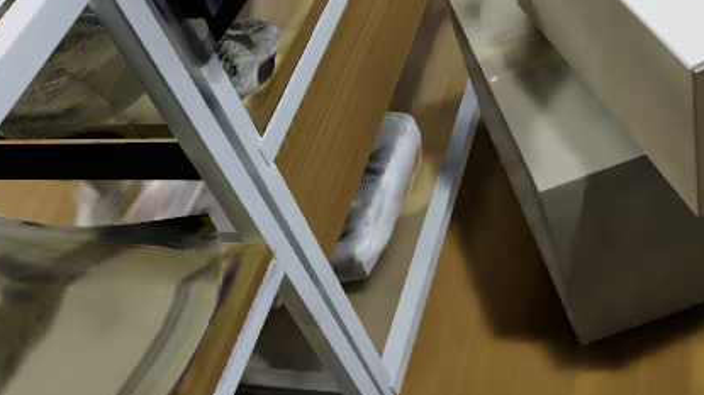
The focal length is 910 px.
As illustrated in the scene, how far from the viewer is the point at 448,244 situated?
120.1 centimetres

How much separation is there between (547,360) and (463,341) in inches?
4.21

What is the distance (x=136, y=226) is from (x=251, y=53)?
0.190 m

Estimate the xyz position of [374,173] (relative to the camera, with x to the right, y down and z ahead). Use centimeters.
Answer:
(3.2, -3.1, 121.8)

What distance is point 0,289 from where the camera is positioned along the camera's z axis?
0.701 metres

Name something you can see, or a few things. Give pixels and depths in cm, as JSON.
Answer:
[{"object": "tan bag", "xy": [14, 334], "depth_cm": 68.2}]

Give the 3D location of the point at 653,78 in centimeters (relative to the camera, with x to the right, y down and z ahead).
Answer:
(24.5, -9.6, 71.7)

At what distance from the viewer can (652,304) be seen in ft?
3.270

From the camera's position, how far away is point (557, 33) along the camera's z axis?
0.930 meters

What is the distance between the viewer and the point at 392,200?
3.976ft

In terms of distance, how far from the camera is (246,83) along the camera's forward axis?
0.782m

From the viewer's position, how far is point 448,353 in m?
1.087

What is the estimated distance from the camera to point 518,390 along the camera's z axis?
102.2cm
